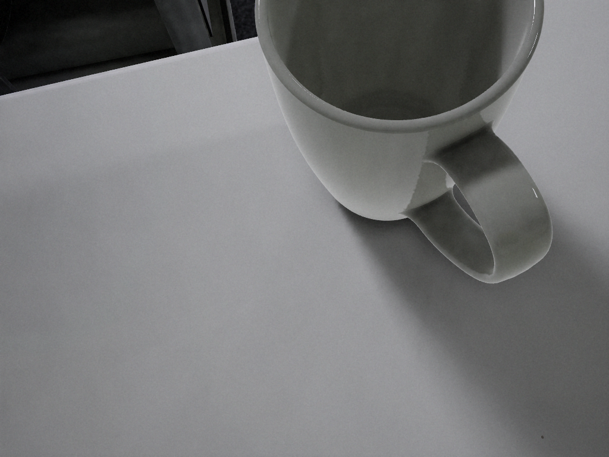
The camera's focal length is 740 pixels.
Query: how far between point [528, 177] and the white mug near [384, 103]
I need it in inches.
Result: 4.3
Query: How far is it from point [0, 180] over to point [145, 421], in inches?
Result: 4.4
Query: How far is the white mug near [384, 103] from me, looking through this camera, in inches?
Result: 10.9
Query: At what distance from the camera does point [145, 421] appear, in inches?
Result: 10.1
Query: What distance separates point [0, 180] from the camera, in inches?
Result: 11.4
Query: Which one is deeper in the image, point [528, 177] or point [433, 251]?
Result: point [433, 251]
